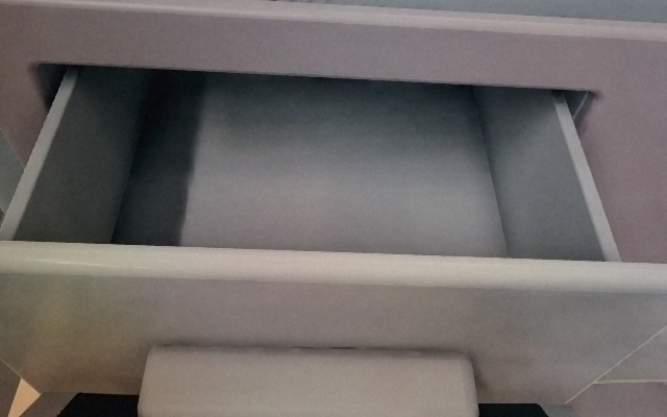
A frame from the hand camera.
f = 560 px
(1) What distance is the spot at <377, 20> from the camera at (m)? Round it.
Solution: 0.08
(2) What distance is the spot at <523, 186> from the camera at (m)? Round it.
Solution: 0.11
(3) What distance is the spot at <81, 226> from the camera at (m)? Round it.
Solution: 0.10
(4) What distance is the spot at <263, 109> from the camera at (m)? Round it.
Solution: 0.14
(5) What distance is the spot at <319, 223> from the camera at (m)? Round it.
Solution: 0.12
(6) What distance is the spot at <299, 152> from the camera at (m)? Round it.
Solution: 0.13
